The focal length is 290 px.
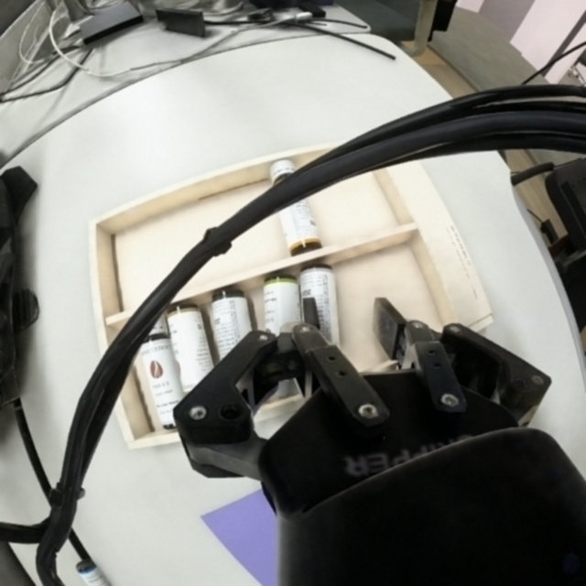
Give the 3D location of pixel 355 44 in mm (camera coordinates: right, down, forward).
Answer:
(91, -362, 298)

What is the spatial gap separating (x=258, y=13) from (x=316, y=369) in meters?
0.50

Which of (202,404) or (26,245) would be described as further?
(26,245)

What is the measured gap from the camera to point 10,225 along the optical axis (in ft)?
0.63

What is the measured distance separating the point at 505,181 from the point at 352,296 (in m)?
0.24

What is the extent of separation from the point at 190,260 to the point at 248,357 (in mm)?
46

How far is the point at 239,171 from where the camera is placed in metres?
0.20

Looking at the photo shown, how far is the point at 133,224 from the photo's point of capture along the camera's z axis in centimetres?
21.4

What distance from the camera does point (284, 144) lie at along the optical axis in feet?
0.79

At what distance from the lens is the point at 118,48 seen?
296mm

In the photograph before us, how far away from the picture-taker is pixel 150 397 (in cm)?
18.4

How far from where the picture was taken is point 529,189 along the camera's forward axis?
1.14m

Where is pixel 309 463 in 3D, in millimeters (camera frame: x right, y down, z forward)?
(4, 42, 62)

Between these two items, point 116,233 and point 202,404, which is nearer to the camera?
point 202,404

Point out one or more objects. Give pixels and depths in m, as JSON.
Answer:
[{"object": "white bottle", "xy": [181, 330], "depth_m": 0.172}]

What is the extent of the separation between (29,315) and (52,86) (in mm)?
430

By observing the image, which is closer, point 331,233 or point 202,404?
point 202,404

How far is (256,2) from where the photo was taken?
0.34 m
